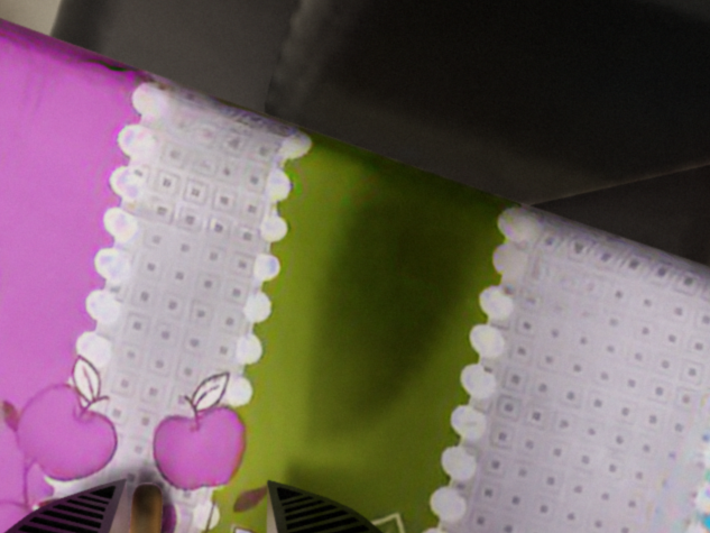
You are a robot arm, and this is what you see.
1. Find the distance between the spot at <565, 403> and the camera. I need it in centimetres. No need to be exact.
Depth: 21 cm.
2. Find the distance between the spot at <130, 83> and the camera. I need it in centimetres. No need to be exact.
Depth: 20 cm.
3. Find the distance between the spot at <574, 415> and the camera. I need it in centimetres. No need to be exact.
Depth: 21 cm.
